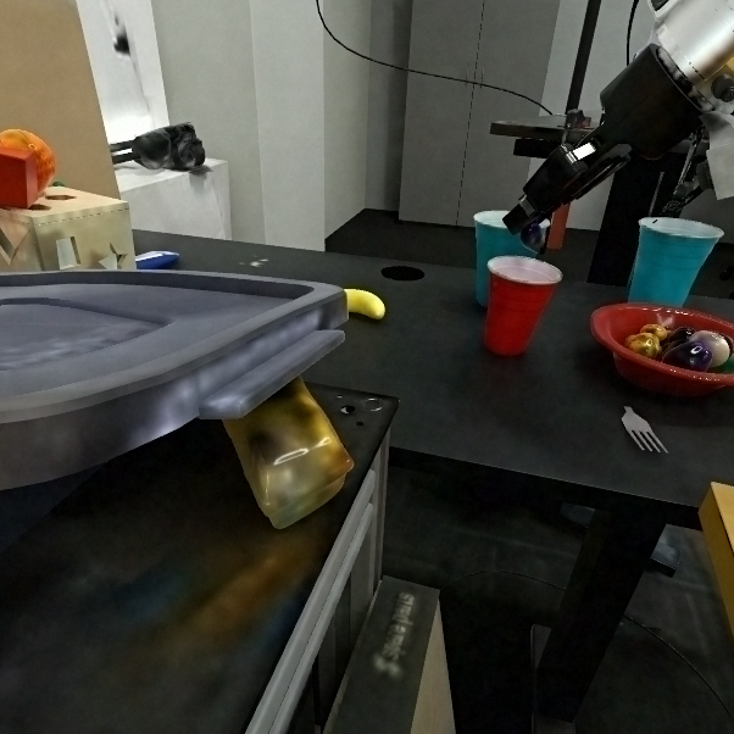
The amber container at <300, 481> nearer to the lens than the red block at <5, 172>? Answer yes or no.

Yes

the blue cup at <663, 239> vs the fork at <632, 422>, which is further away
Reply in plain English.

Between the fork at <632, 422> and the blue cup at <663, 239>, the one that lies farther from the camera is the blue cup.

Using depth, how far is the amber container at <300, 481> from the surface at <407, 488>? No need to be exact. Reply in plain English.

The estimated distance from the surface at <407, 488> to the amber container at <300, 481> is 1.23 m.

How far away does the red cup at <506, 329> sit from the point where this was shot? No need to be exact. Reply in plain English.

The red cup at <506, 329> sits 0.56 m from the camera.

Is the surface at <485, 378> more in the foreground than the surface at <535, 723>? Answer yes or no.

Yes

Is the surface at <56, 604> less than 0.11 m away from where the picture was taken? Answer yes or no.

No

